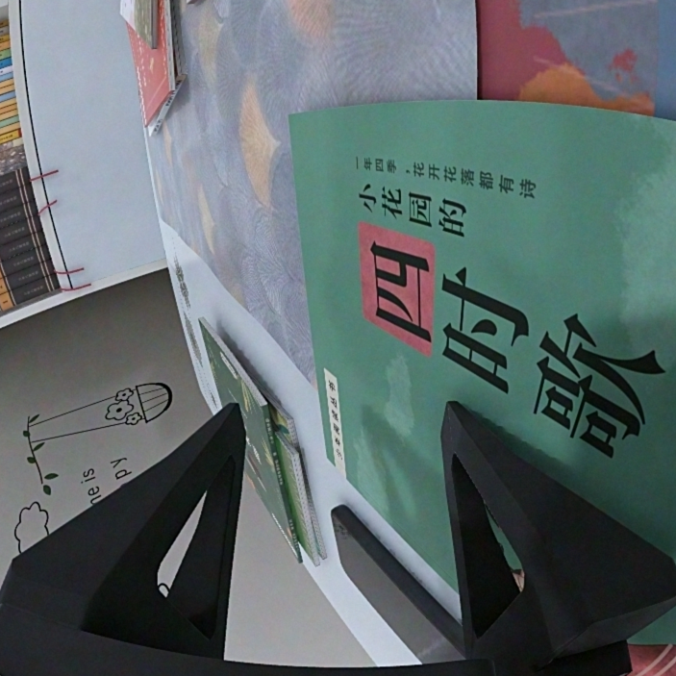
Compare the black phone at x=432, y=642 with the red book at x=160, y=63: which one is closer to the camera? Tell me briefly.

The black phone.

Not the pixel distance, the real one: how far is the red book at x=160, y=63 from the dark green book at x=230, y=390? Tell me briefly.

Straight line: 12.1 in.

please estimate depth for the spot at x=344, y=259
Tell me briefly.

About 5.5 in.

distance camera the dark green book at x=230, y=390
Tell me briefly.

It's about 15.6 in away.

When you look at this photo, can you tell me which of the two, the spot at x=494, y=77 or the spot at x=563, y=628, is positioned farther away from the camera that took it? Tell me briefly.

the spot at x=494, y=77

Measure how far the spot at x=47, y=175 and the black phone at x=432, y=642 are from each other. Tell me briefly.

About 28.2 in.

